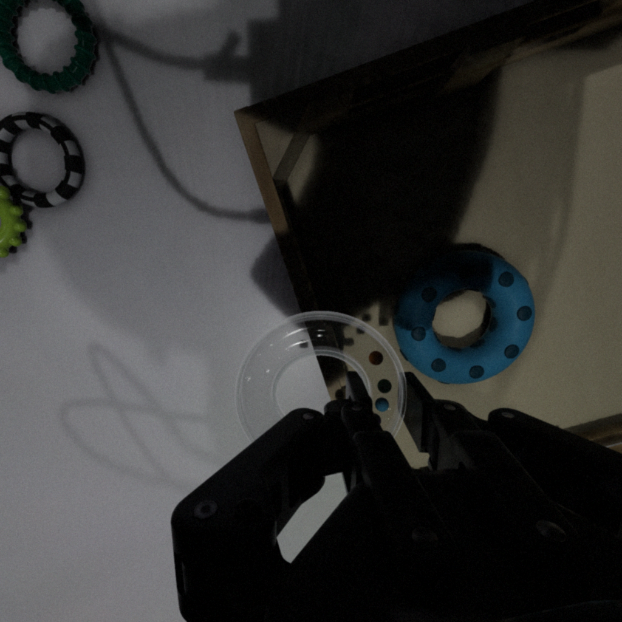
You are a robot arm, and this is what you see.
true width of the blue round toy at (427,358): 9 cm
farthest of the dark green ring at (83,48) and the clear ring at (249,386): the dark green ring
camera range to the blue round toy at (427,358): 22 cm
